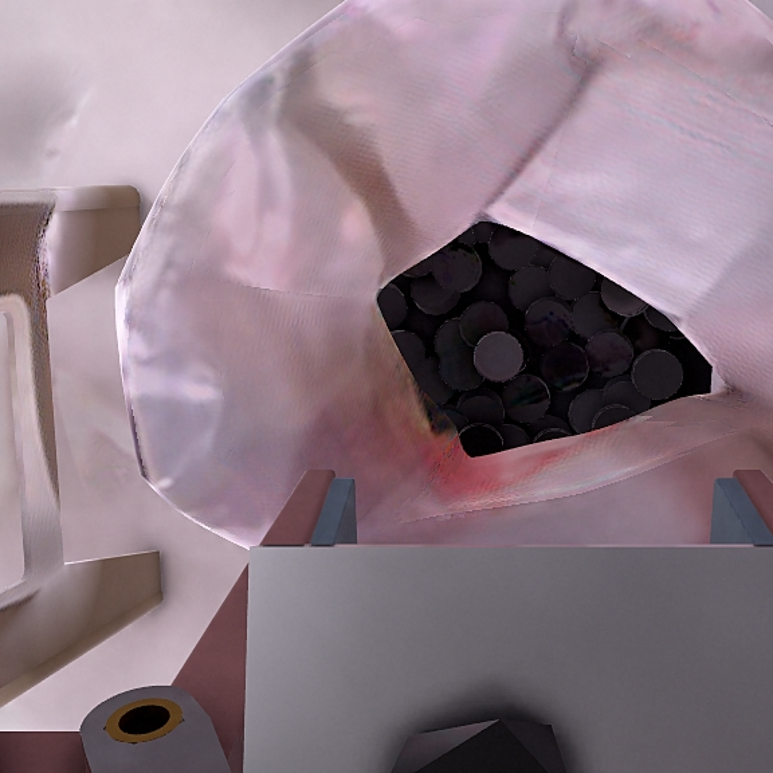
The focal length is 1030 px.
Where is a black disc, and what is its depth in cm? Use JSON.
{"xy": [652, 376], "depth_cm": 69.0}
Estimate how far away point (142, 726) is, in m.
0.09
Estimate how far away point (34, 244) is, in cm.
66.4
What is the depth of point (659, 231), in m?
0.44
